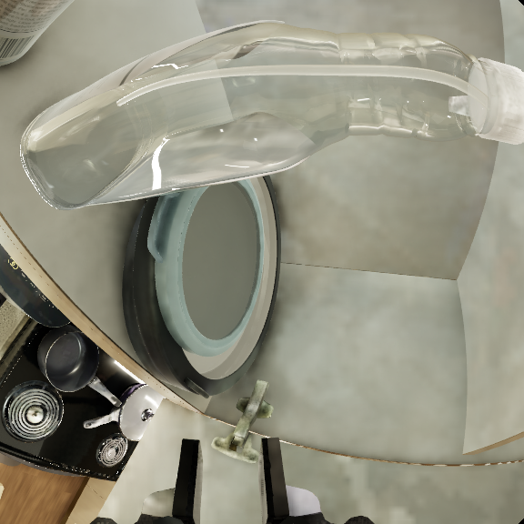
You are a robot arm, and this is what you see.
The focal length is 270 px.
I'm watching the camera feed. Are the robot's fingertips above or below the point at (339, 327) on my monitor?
Below.
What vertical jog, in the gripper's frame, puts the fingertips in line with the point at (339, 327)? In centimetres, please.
9.6 centimetres down.
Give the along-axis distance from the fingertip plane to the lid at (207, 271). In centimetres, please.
13.7 centimetres.
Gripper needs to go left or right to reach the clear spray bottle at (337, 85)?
Right.
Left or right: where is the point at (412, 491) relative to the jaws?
Right.
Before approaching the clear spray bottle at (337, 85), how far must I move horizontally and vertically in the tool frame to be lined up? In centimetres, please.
3.2 centimetres to the right, 13.9 centimetres up.
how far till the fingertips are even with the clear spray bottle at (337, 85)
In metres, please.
0.008 metres.
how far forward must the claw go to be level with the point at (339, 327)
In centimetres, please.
25.7 centimetres.
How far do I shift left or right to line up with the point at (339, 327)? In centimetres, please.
16.4 centimetres to the right.
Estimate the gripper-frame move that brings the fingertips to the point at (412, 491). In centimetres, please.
20.4 centimetres to the right, 18.9 centimetres down, 1.8 centimetres forward.
